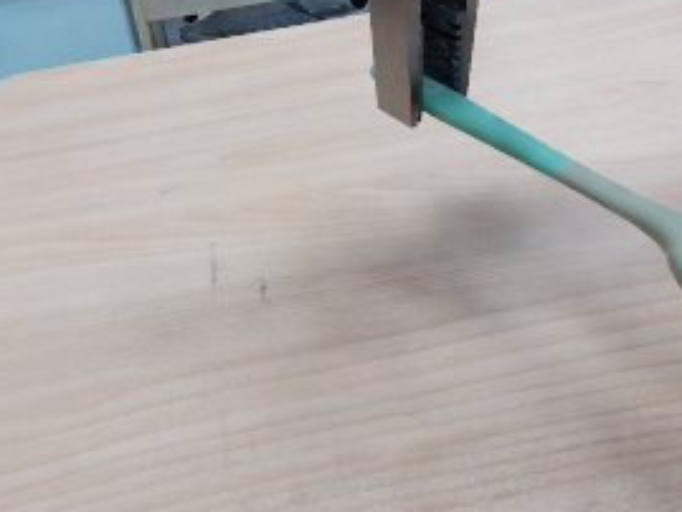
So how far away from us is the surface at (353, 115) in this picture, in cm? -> 39.6 cm
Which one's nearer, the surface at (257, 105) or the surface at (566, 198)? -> The surface at (566, 198)
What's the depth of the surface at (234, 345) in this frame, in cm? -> 25.1 cm
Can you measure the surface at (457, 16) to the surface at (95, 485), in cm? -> 20.3 cm
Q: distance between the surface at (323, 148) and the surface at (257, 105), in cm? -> 7.3 cm
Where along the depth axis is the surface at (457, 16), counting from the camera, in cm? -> 24.8 cm
